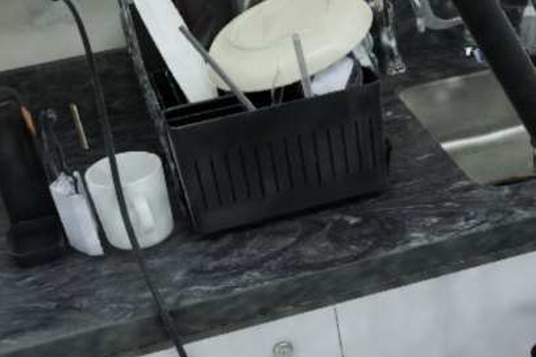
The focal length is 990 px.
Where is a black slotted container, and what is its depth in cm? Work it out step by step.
Location: (331, 146)
Edge pixels: (179, 172), (382, 127)
Size in pixels = √((382 − 179)² + (172 − 127)²) = 208 px
Real size ≈ 25.4 cm
Distance = focal length × real size ÷ size in pixels = 990 × 25.4 ÷ 208 = 120.9 cm
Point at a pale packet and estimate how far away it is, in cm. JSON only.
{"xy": [80, 232], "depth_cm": 121.5}
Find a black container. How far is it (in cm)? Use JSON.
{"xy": [30, 202], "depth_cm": 127.1}
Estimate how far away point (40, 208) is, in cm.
128.2
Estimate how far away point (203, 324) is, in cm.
114.6
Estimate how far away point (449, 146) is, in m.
1.67
